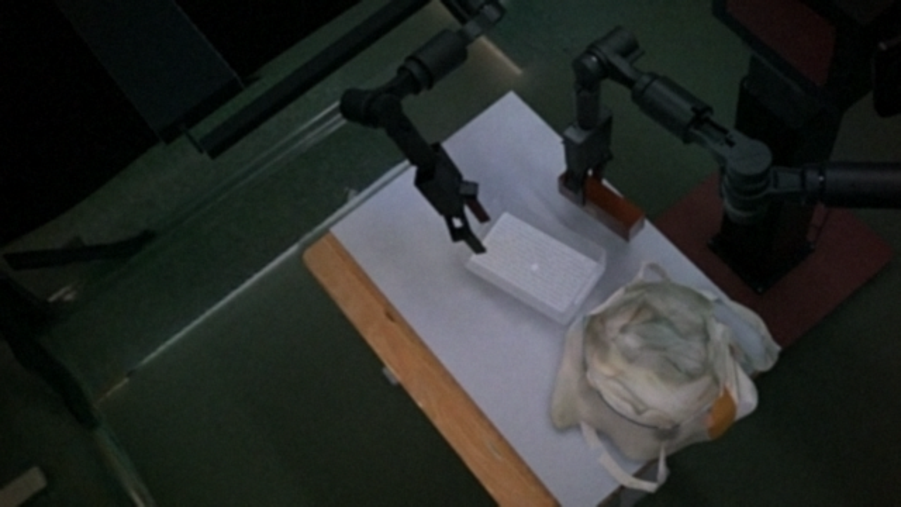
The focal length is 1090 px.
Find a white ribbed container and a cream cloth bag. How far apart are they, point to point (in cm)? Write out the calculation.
White ribbed container: pixel (518, 255), depth ≈ 219.1 cm
Cream cloth bag: pixel (690, 387), depth ≈ 199.9 cm
Offset across the image ≈ 38.8 cm
Depth offset = 219.1 - 199.9 = 19.2 cm
Straight-line distance = sqrt(offset across the image^2 + depth offset^2) = sqrt(38.8^2 + 19.2^2) = 43.3 cm
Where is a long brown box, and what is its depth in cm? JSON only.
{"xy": [622, 210], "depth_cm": 207.0}
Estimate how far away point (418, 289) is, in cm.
220.2
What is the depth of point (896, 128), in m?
2.893
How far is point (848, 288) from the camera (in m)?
2.691
